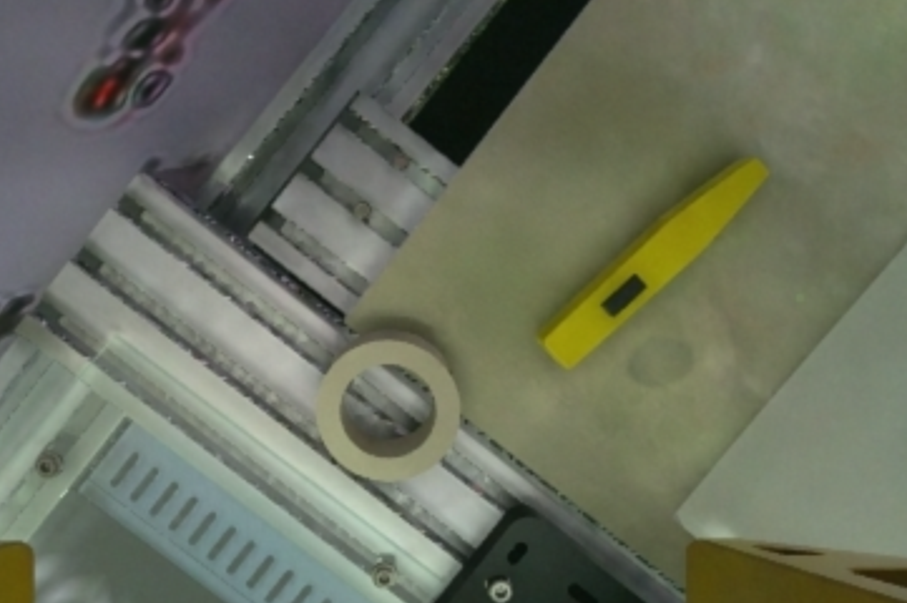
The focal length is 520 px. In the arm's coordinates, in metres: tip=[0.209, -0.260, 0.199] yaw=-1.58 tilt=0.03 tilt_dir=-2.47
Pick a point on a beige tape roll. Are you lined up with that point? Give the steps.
Beige tape roll: pixel (425, 440)
Going straight down, the gripper lands at: (375, 351)
Error right in the image: about 0.021 m
Error up in the image: about -0.037 m
Image right, in the arm's axes = (cos(yaw), sin(yaw)) = (cos(-1.58), sin(-1.58)) = (-0.009, -1.000)
Image up, in the arm's axes = (-sin(yaw), cos(yaw)) = (1.000, -0.009)
Move = error right * image right + error up * image up = 0.021 * (-0.009, -1.000) + (-0.037) * (1.000, -0.009) = (-0.037, -0.021) m
Goal = tip + move = (0.209, -0.260) + (-0.037, -0.021) = (0.172, -0.281) m
Length of the move = sqrt((-0.037)^2 + (-0.021)^2) = 0.043 m
Lined up (within 0.02 m)? 0.043 >= 0.02, so no
